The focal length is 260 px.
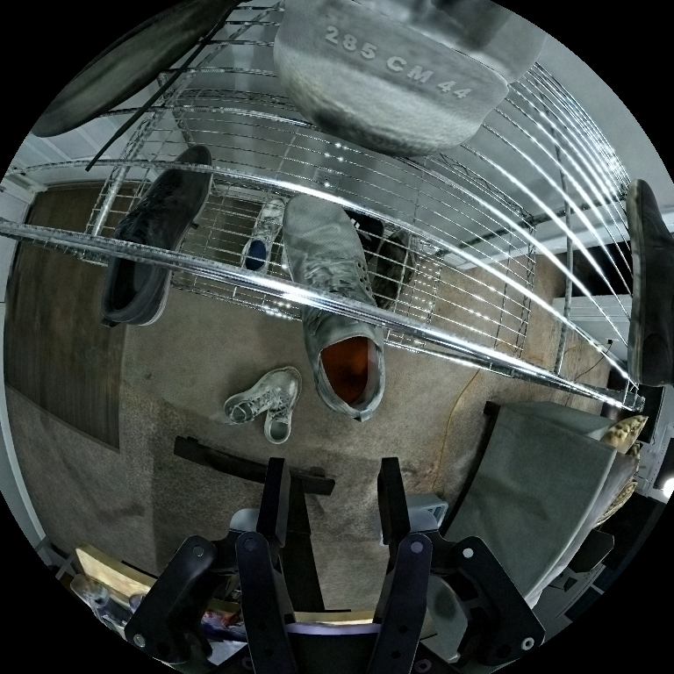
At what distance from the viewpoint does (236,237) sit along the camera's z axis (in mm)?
865

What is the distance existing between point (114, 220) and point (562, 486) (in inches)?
80.63

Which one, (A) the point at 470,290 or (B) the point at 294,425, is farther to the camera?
(A) the point at 470,290

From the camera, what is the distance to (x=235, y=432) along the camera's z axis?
0.90 metres

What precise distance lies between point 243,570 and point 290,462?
101.5 centimetres

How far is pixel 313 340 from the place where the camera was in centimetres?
26.8

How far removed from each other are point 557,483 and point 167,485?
1588 mm

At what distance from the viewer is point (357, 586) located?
108.5 cm

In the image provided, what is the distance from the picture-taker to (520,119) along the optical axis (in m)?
0.25

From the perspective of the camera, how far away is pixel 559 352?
11.2 centimetres

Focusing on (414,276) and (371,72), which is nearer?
(371,72)

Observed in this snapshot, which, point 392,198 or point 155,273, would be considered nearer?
point 155,273

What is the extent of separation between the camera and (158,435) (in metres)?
0.83

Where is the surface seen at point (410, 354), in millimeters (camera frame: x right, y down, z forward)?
(306, 71, 1034)

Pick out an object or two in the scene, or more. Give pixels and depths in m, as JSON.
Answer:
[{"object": "grey white sneaker", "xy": [270, 389], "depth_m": 0.851}, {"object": "metal wire shoe rack", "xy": [302, 294], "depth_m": 0.075}]

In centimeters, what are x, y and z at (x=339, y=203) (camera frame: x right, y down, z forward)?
(0.1, -4.4, 7.6)

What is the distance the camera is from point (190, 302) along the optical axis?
2.765 ft

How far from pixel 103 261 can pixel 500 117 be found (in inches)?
31.11
